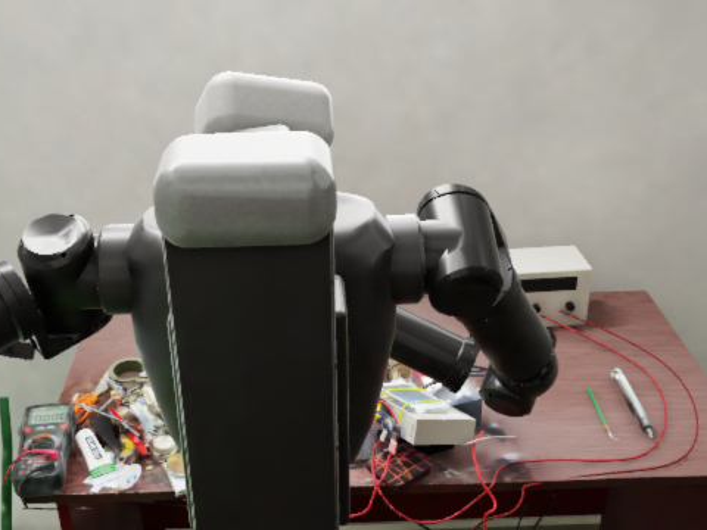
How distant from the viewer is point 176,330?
83.9cm

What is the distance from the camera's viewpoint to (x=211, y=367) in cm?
85.9

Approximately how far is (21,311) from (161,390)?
0.596 feet

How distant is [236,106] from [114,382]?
2.688 ft

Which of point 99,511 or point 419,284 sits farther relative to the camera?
point 99,511

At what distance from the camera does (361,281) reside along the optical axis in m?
1.011

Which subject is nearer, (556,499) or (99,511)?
(99,511)

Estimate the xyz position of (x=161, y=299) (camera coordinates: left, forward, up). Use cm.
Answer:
(20.7, 100.3, -3.7)

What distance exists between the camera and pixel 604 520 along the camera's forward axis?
231.7 cm

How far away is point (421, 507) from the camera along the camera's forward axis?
2271 millimetres

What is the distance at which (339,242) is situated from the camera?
100.2 centimetres

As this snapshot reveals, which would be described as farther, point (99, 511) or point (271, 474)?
point (99, 511)

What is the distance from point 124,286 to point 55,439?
1.984 ft

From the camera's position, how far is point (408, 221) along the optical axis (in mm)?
1062

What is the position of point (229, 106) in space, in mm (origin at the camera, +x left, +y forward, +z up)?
(139, 1046, 177)

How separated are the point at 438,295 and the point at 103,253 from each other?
1.220 ft

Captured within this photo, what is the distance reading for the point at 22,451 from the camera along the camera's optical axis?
149.5 cm
